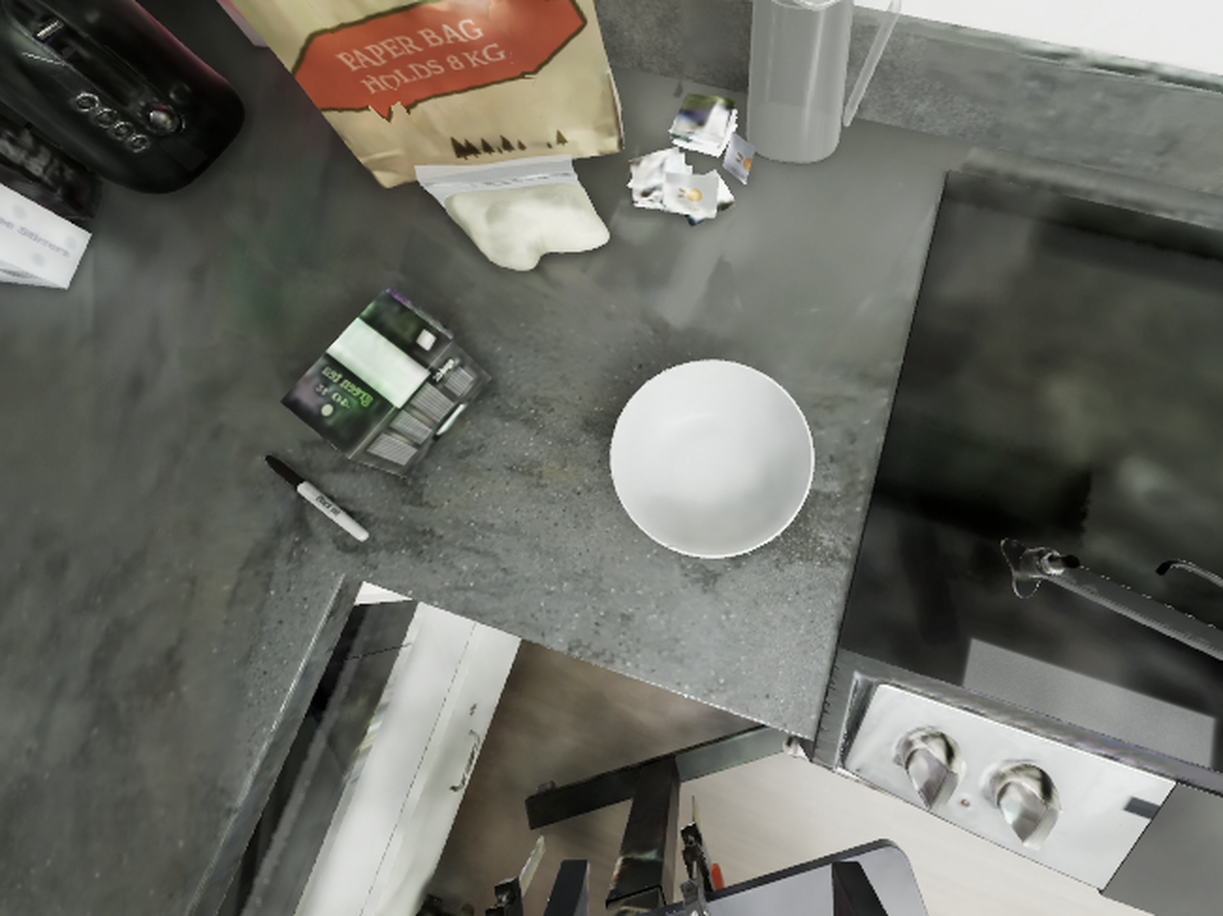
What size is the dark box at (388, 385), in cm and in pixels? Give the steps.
True span ≈ 13.5 cm
Edge pixels: (336, 447), (442, 323)
Apparent span = sqrt((442 - 336)^2 + (447 - 323)^2) = 163 px
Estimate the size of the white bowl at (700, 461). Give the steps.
True span ≈ 17.3 cm
Edge pixels: (621, 413), (802, 504)
Apparent span = sqrt((802 - 621)^2 + (504 - 413)^2) = 203 px
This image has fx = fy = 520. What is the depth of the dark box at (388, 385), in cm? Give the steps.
Depth = focal length * true span / apparent span = 520 * 13.5 / 163 = 43.1 cm
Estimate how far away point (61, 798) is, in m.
0.455
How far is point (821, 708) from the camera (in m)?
0.445
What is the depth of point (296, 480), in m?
0.501
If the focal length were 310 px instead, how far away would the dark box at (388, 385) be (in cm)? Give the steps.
Depth = focal length * true span / apparent span = 310 * 13.5 / 163 = 25.7 cm
